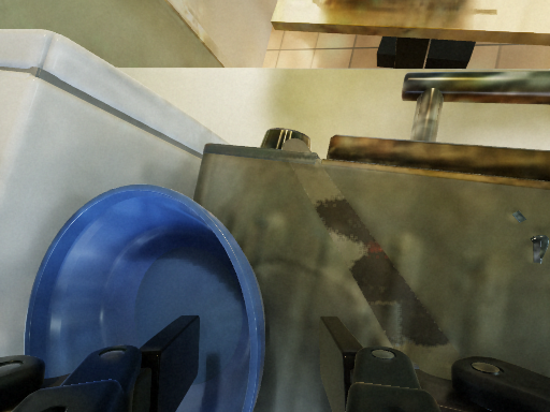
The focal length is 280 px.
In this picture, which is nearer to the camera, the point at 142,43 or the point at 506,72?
the point at 506,72

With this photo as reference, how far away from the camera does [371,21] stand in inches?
22.28

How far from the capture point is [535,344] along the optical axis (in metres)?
0.094

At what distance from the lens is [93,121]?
16.9cm

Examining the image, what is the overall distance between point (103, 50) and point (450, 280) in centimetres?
97.4

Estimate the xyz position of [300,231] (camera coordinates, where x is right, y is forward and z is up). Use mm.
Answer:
(12, 128, -12)

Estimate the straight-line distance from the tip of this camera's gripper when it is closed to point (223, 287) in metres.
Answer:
0.037

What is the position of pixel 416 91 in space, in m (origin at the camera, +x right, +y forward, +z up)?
(0.071, 0.140, 0.058)

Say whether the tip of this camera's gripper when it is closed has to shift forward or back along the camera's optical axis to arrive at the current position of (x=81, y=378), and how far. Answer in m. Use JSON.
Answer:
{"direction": "back", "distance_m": 0.056}

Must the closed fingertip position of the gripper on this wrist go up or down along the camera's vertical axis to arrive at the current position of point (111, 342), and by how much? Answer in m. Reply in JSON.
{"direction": "down", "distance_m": 0.019}

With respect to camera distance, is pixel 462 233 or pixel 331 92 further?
pixel 331 92

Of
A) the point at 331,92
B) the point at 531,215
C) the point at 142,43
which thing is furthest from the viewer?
the point at 142,43

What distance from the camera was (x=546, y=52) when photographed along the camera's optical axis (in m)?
1.104

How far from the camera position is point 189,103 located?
1.631 feet

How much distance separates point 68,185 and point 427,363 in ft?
0.663

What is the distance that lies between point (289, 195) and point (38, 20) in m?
0.846

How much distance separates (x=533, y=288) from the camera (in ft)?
0.315

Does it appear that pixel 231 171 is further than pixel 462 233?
Yes

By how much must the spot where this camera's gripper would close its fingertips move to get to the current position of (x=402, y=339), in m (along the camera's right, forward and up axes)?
(0.056, 0.002, 0.001)

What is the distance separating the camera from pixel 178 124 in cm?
23.0

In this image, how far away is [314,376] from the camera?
0.385ft

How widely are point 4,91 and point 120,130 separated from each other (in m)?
0.056

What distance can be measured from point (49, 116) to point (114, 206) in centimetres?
6.9

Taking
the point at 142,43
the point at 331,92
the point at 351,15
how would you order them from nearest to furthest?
the point at 331,92 < the point at 351,15 < the point at 142,43

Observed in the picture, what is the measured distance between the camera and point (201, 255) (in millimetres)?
142

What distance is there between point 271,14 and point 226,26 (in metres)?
0.472

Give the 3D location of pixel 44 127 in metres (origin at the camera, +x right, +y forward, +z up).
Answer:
(-0.122, 0.147, 0.042)
